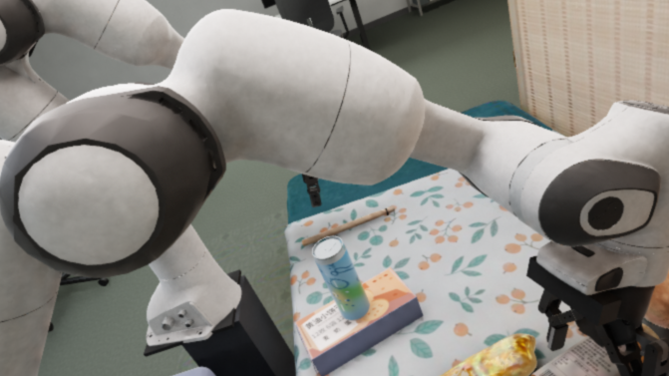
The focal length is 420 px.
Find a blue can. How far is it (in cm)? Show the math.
Pixel: (342, 293)
Opposite edges: (323, 238), (360, 318)
Span in pixels = √((360 - 323)² + (318 - 238)²) = 88 px
Real span ≈ 15.0 cm
Distance = focal length × real span / span in pixels = 420 × 15.0 / 88 = 71.6 cm
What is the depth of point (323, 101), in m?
0.280
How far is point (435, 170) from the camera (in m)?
1.088
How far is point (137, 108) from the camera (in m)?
0.231
